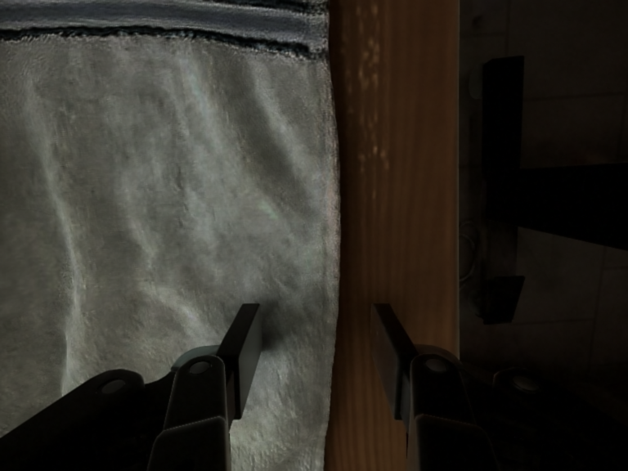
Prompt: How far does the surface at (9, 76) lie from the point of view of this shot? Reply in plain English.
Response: The distance between the camera and the surface at (9, 76) comes out to 103mm.

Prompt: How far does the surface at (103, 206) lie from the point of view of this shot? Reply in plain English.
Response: The distance between the camera and the surface at (103, 206) comes out to 110mm.

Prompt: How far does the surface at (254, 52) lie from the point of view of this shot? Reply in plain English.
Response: The distance between the camera and the surface at (254, 52) comes out to 102mm.

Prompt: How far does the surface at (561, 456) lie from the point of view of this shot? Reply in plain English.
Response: The distance between the camera and the surface at (561, 456) comes out to 65mm.

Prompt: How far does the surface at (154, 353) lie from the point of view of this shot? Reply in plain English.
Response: The distance between the camera and the surface at (154, 353) comes out to 125mm.

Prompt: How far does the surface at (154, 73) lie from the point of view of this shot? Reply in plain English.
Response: The distance between the camera and the surface at (154, 73) comes out to 104mm.

